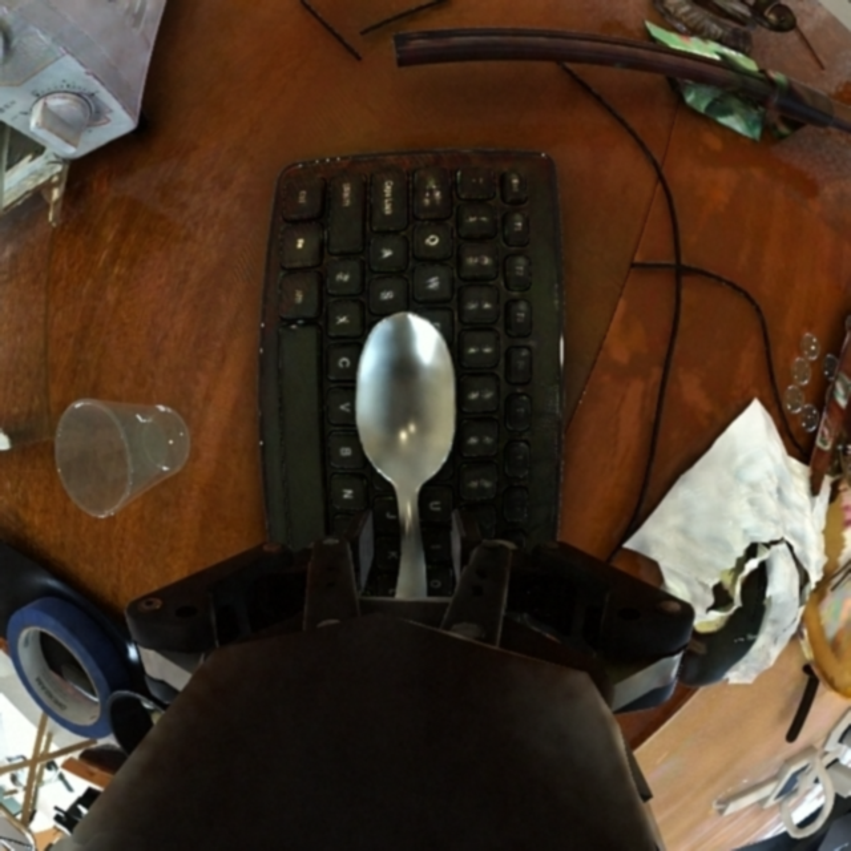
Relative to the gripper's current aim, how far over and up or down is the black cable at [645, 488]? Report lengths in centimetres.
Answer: 11.9 right; 1.2 up
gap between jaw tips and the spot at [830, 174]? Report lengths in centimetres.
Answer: 39.8
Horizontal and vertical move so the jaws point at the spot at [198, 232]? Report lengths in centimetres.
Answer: 11.5 left; 14.7 up
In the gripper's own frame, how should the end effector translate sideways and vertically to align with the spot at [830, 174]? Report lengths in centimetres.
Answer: 31.7 right; 23.8 up
